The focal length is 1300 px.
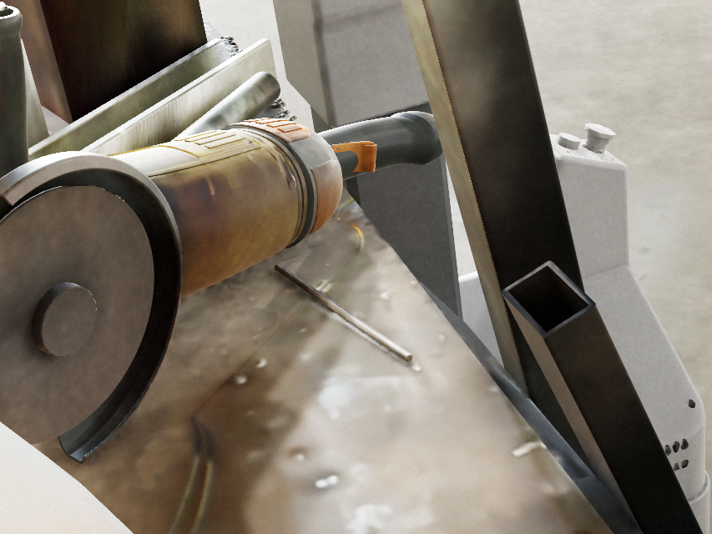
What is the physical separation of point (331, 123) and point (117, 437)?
2.172ft

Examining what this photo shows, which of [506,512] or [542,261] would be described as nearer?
[506,512]

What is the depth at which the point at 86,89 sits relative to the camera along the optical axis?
47.41 inches

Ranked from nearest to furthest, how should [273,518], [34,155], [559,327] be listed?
[559,327], [273,518], [34,155]

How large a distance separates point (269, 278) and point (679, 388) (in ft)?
2.728

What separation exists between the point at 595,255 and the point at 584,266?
0.020 meters

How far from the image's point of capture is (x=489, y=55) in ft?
2.201

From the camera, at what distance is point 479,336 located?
173.3 cm

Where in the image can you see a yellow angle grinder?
[133, 244]

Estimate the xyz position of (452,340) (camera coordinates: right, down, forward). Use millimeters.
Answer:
(63, 48, 840)

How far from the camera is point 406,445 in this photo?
757mm

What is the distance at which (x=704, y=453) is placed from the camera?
162.3 centimetres

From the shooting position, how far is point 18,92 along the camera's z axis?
0.748 m

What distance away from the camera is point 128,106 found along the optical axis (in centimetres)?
118.8

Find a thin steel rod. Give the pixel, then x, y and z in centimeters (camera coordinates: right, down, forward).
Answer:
[366,329], at (0.7, 4.2, 85.6)

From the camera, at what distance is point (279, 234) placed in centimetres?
90.9

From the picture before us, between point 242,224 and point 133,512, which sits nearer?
point 133,512

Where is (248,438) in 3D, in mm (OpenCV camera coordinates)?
(-65, 104, 783)

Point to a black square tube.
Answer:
(558,310)

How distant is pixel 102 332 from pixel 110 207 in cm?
7.8
